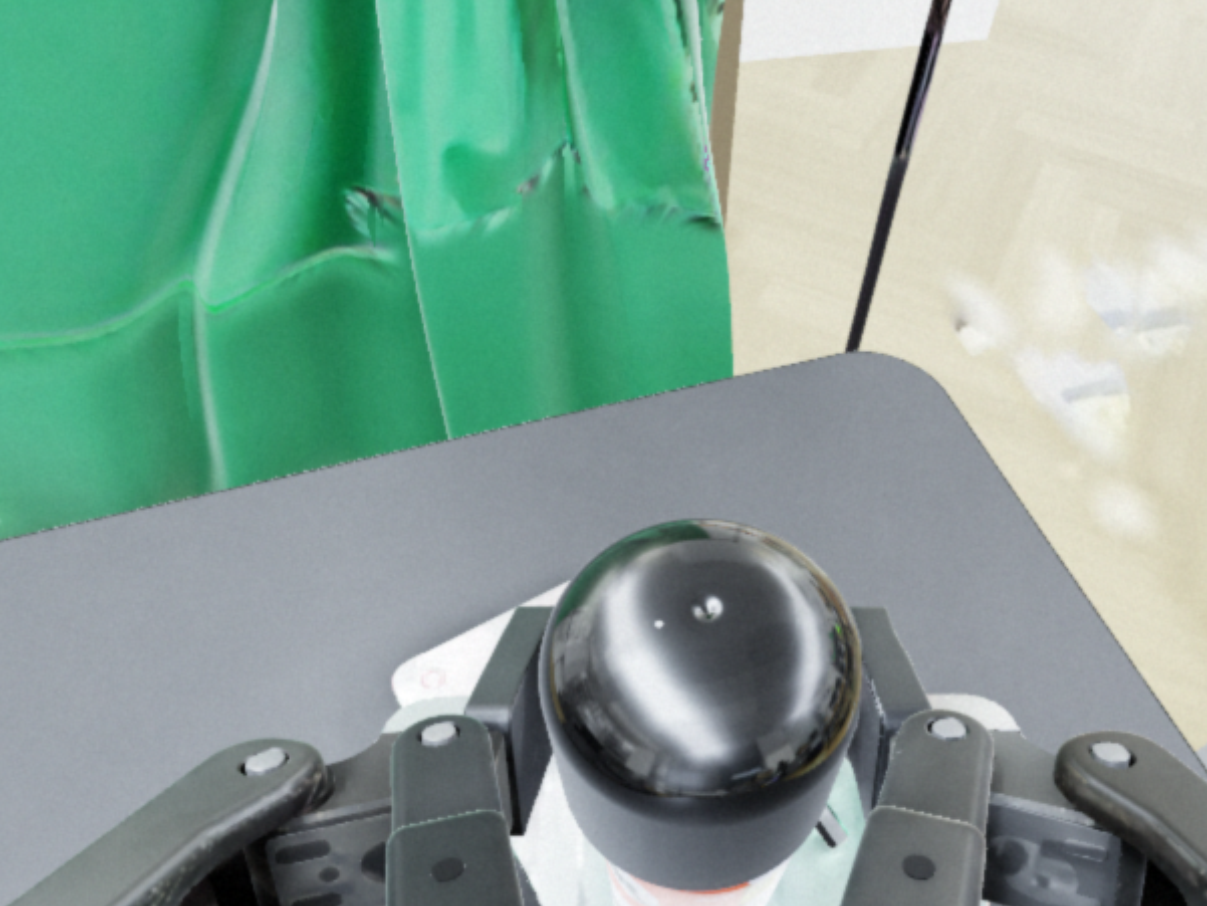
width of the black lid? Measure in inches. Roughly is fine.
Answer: 2 in
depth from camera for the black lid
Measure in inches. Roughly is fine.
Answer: 5 in
